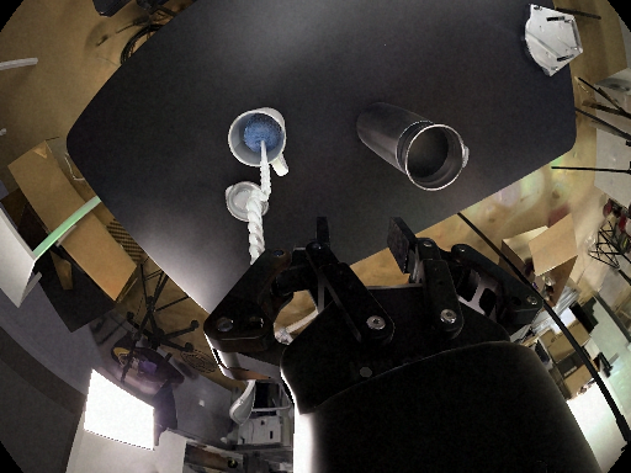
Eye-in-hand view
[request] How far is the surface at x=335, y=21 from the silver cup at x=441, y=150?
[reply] about 29.9 centimetres
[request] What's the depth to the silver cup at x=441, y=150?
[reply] about 32.4 centimetres
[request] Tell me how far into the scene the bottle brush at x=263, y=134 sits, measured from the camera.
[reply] about 37.5 centimetres
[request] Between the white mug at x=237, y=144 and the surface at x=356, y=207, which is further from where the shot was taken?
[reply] the surface at x=356, y=207
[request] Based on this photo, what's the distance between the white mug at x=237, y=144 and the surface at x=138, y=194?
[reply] about 31.6 centimetres
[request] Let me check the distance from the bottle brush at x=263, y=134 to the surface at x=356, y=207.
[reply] about 27.2 centimetres
